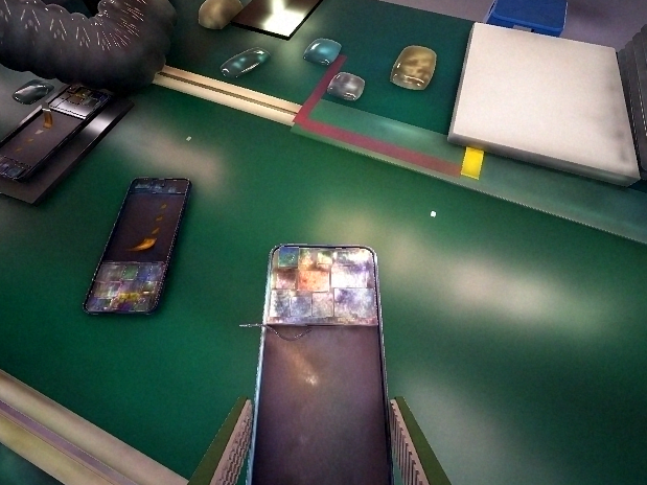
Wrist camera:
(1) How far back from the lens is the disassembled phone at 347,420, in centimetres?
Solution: 14 cm
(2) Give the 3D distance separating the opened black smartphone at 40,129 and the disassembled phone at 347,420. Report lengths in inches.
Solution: 21 in
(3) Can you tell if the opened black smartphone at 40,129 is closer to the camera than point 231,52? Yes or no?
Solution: yes
